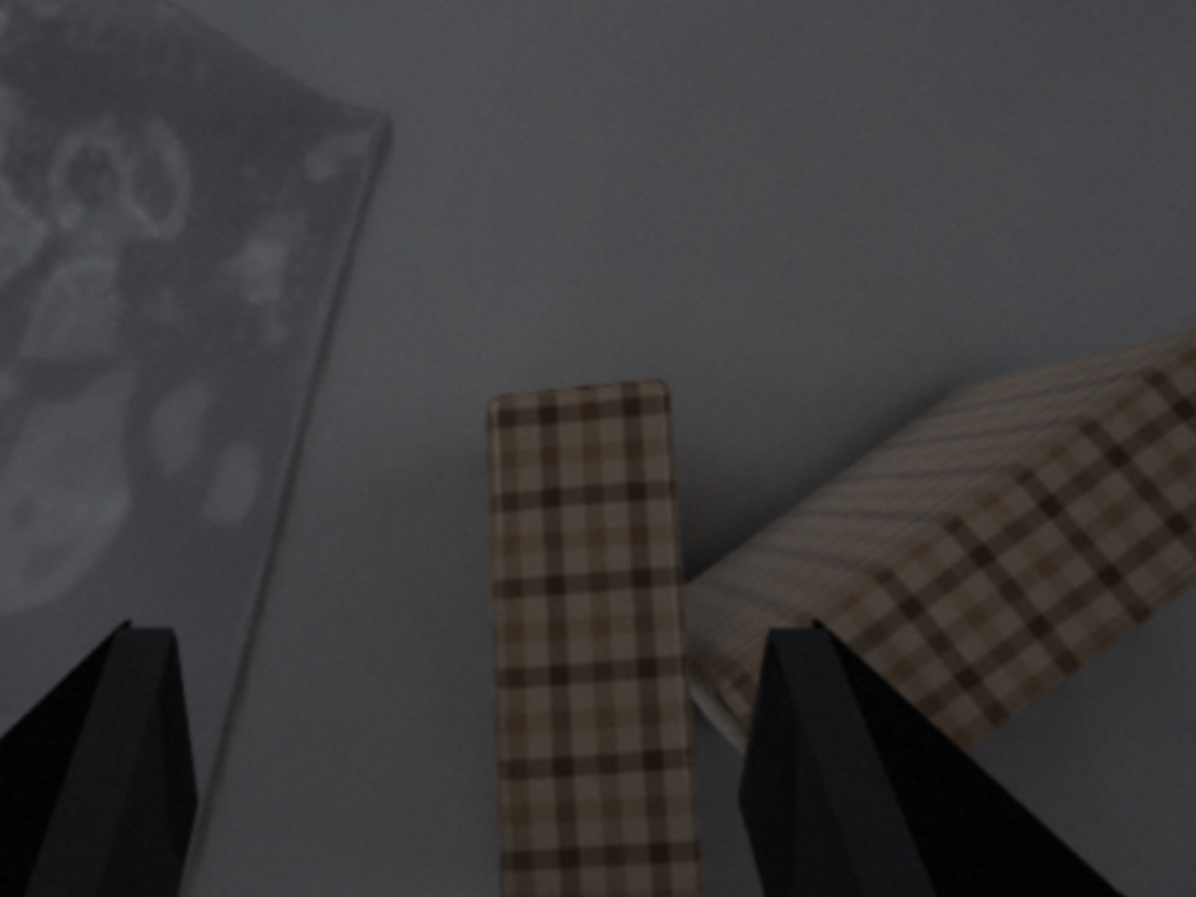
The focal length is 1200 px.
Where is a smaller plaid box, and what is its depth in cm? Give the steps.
Position in the image: (599, 795)
Edge pixels: (492, 667), (688, 661)
Size in pixels = sqrt((688 - 492)^2 + (667 - 661)^2) = 196 px
Physical size ≈ 3.0 cm
Depth = focal length * physical size / size in pixels = 1200 * 3.0 / 196 = 18.4 cm
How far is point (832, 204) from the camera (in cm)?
30.5
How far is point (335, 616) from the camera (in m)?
0.288
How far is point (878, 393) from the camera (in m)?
0.297
